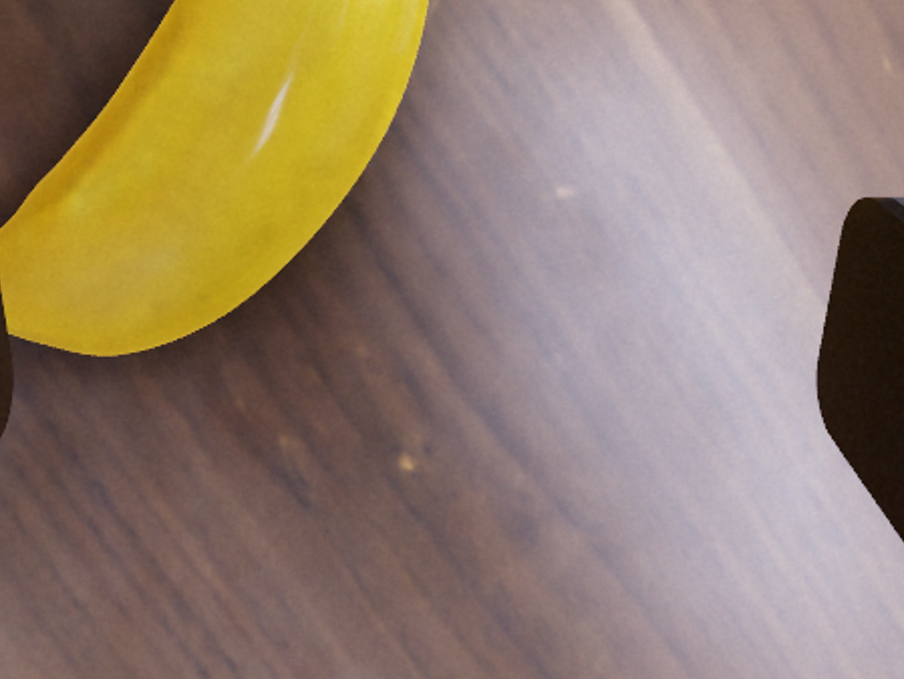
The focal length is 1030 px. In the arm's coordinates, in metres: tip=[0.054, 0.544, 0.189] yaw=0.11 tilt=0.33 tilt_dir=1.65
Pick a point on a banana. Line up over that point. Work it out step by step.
Banana: pixel (139, 198)
Going straight down, the gripper lands at: (393, 217)
Error right in the image ≈ -0.038 m
Error up in the image ≈ 0.005 m
Image right, in the arm's axes = (cos(yaw), sin(yaw)) = (cos(0.11), sin(0.11)) = (0.994, 0.110)
Image up, in the arm's axes = (-sin(yaw), cos(yaw)) = (-0.110, 0.994)
Move = error right · image right + error up · image up = -0.038 · (0.994, 0.110) + 0.005 · (-0.110, 0.994) = (-0.038, 0.001) m
Target = tip + move = (0.054, 0.544) + (-0.038, 0.001) = (0.016, 0.545) m
Length of the move = √((-0.038)² + 0.001²) = 0.038 m
Lined up before the move (within 0.02 m)? 0.038 ≥ 0.02, so no
